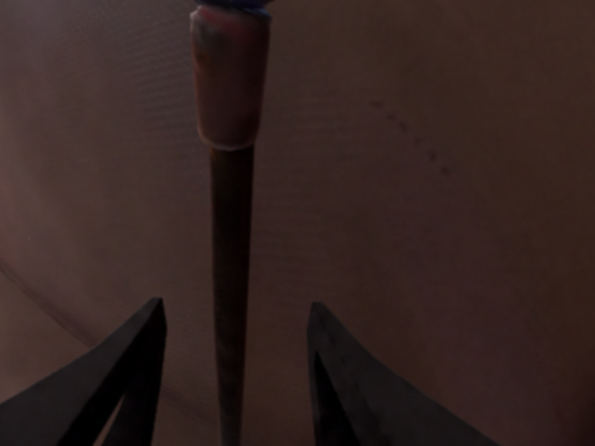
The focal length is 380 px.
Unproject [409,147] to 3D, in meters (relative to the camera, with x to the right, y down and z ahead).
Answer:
(0.089, -0.058, 0.282)

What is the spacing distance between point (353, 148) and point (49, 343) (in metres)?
0.842

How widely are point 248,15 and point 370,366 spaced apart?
0.093 m

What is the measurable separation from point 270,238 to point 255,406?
1.044 ft

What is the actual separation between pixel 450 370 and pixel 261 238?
24.8cm

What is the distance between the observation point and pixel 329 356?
85 millimetres

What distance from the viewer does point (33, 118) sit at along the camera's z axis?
47.2 cm

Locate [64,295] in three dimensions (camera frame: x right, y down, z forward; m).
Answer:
(-0.495, 0.165, 0.685)

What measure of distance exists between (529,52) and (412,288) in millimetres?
224

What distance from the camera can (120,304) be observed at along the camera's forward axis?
0.576 metres

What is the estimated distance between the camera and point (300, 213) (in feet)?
1.148

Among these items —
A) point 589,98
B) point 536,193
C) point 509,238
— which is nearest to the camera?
point 589,98

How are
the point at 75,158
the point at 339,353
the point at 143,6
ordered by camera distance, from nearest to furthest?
the point at 339,353 → the point at 143,6 → the point at 75,158

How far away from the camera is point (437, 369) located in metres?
0.365

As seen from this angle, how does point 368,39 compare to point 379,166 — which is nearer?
point 368,39

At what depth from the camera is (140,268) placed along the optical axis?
1.641 ft

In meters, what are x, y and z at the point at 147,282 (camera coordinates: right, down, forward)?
(-0.215, 0.089, 0.508)

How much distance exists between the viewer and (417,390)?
6.3 cm

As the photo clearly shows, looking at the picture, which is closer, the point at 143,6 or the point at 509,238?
the point at 509,238

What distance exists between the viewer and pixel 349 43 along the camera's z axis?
263mm

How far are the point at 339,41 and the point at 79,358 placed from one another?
27.4 cm

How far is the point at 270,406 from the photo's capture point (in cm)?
52.1

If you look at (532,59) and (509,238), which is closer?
(532,59)
